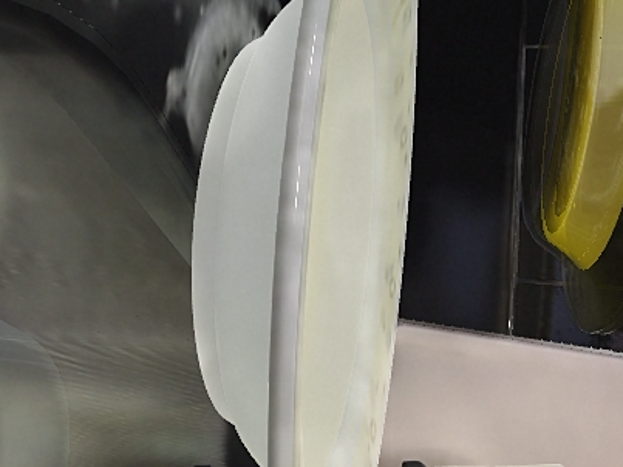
Question: How far apart are the white plate seen at (316, 334) and the yellow dish seen at (619, 126) in real space, point to point? Tell me briefly.
Answer: Around 15.3cm, point to point.

Question: How far away does the yellow dish seen at (619, 126) sit from the point where this was shot? Tell me briefly.
Answer: About 28.1cm.

Question: Is the separation between the white plate seen at (316, 334) and the camera under 10cm? True or false?
Answer: False.

Question: The point at (538, 367) farther than the point at (204, 194) by? Tell me briefly.
Answer: Close to 25.1cm.

Question: Which of the point at (88, 266) and the point at (436, 56) is at the greater distance from the camera? Answer in a sentence.
Answer: It would be the point at (436, 56).

Question: Give me the depth of the point at (374, 274). Answer in a sentence.
Answer: It's 26.4cm away.

Question: From the camera, how far is the point at (141, 105)? Answer in a sentence.
Answer: It's roughly 12.2cm from the lens.

